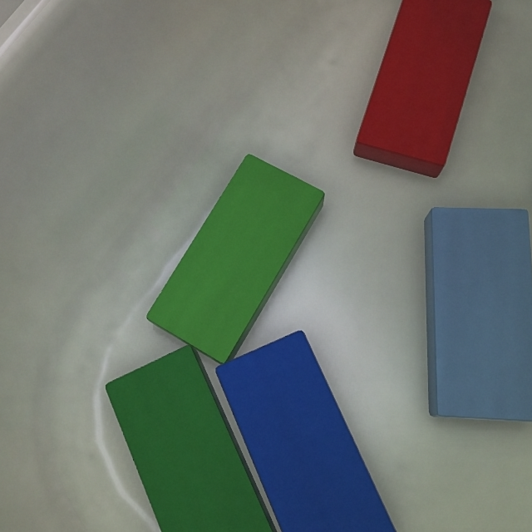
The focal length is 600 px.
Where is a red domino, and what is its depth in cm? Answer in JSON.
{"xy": [391, 125], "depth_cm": 13.0}
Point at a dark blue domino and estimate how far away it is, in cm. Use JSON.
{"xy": [285, 398], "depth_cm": 11.8}
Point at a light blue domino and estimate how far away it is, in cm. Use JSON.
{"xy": [489, 256], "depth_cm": 12.1}
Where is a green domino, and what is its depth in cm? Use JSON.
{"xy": [236, 272], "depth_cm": 12.5}
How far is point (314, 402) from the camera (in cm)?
11.7
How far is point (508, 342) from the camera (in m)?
0.12
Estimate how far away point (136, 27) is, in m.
0.10
